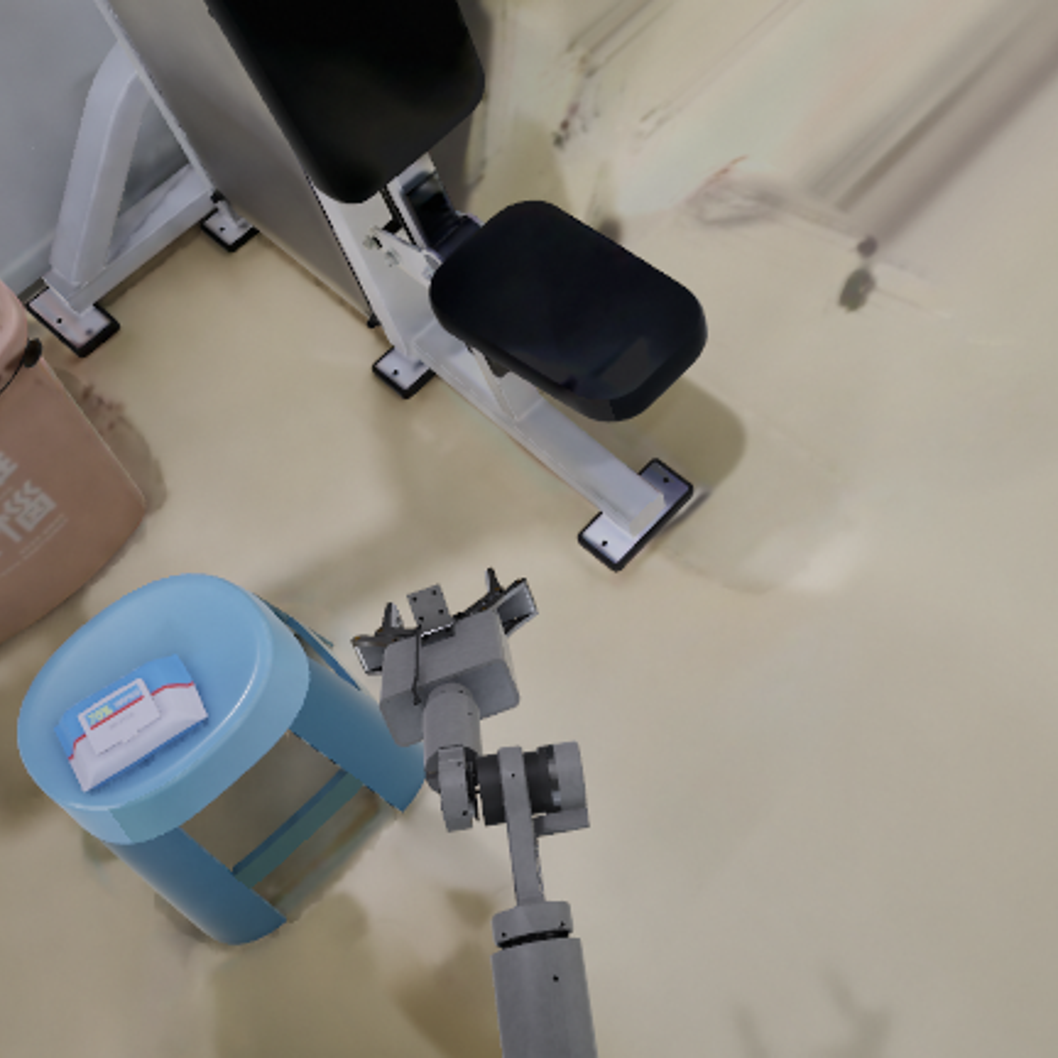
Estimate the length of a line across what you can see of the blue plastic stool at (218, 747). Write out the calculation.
True size ≈ 42.3 cm
Edge pixels: (90, 619), (308, 837)
Size in pixels = √((308 − 90)² + (837 − 619)²) = 308 px
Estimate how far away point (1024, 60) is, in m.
2.638
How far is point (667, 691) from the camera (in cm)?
209.6
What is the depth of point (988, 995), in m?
1.880
